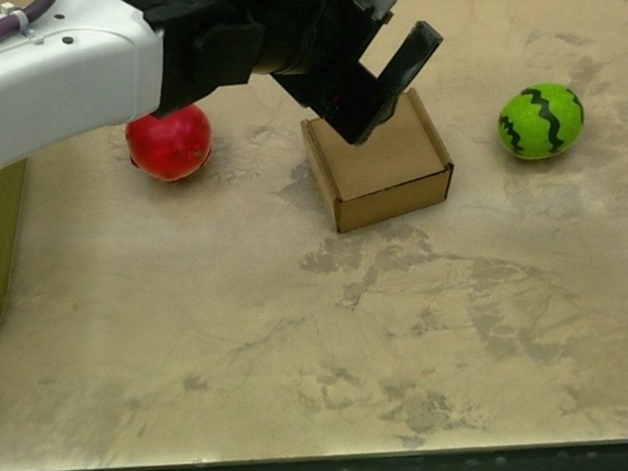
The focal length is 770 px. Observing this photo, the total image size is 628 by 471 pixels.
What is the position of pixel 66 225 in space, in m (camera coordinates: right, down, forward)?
(-0.255, -0.011, 0.787)

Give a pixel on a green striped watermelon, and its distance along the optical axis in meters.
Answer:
[559, 119], 0.736 meters

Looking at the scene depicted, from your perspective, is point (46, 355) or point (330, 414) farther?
point (46, 355)

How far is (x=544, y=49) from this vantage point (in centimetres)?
86.4

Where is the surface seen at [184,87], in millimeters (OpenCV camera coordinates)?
(-69, -79, 409)

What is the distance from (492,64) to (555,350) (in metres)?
0.336

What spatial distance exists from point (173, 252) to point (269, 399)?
182 millimetres

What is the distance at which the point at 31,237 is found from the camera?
2.564ft

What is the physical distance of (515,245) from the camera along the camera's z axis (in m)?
0.743

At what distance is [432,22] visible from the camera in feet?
2.935

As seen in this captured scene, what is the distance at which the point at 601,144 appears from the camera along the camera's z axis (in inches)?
31.29

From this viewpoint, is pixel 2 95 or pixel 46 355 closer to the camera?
pixel 2 95

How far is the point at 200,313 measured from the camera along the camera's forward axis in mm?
728

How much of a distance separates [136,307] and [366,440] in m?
0.250

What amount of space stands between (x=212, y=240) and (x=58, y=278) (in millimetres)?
156

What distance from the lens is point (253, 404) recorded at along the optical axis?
68.0 centimetres

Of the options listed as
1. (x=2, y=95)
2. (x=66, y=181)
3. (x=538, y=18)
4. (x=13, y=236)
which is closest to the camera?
(x=2, y=95)

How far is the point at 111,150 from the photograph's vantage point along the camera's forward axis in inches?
32.73
